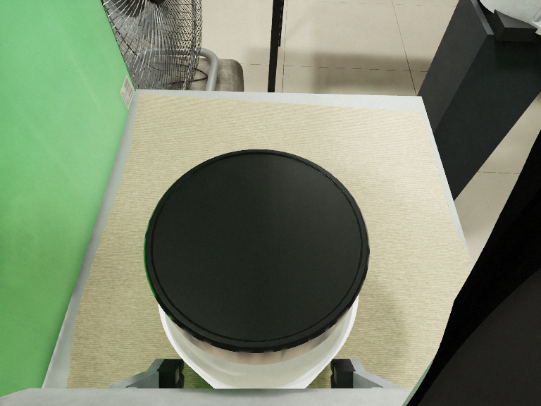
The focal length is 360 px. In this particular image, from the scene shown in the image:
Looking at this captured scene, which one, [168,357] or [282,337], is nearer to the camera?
[282,337]

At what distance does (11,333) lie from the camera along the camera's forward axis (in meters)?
0.238

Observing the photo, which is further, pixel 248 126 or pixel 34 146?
pixel 248 126

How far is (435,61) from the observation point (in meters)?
0.712

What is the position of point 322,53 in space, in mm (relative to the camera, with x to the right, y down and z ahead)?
(257, -729, 1746)

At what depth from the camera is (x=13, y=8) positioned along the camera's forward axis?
0.782 ft

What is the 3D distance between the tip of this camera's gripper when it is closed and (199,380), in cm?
10.2

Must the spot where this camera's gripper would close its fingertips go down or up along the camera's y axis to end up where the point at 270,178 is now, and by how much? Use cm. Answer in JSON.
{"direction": "up", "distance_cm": 10.3}

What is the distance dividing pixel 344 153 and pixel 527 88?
0.435 m

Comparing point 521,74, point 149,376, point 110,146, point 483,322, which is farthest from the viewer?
point 521,74

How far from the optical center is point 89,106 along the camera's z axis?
13.21 inches

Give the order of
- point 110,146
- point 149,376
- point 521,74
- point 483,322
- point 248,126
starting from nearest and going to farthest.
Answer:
point 483,322, point 149,376, point 110,146, point 248,126, point 521,74

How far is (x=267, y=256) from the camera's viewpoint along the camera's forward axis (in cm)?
15.3

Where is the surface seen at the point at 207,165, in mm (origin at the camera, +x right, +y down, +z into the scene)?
(-32, -19, 180)

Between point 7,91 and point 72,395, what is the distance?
0.200 m

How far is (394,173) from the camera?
1.265 feet

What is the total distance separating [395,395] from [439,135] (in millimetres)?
674

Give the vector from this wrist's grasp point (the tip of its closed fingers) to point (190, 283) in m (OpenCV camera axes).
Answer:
(-0.026, -0.058, -0.048)

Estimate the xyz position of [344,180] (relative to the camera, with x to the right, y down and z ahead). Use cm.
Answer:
(7.9, -2.4, 38.0)

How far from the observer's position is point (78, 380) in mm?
273

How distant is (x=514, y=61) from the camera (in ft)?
1.862

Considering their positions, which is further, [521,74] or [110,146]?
[521,74]

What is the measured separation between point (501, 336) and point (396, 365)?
0.303m

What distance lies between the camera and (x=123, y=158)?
394 millimetres

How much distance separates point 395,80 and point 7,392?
173.3 centimetres

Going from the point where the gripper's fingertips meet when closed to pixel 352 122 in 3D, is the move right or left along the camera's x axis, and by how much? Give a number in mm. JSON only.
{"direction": "right", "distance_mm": 105}

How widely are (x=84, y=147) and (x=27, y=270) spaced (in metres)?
0.123
